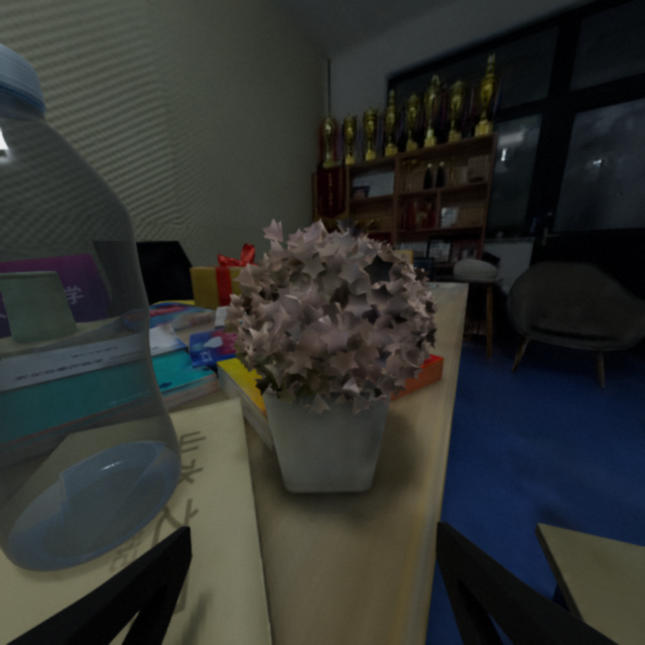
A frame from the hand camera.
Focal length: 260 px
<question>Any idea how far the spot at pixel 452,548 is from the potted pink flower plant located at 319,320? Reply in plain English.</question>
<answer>Straight line: 0.088 meters.</answer>
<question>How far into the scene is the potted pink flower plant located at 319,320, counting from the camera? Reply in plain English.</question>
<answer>Its depth is about 0.108 meters.</answer>
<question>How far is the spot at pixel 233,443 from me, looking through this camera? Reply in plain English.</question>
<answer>0.194 meters.</answer>
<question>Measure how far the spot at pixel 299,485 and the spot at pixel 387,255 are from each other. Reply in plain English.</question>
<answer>0.152 meters or so.</answer>
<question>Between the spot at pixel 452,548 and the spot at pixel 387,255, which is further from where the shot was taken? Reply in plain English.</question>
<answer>The spot at pixel 387,255, by depth.</answer>
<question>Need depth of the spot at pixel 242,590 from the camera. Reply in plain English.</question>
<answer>0.108 meters or so.</answer>
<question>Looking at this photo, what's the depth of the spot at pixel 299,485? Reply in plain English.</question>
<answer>Depth: 0.167 meters.</answer>
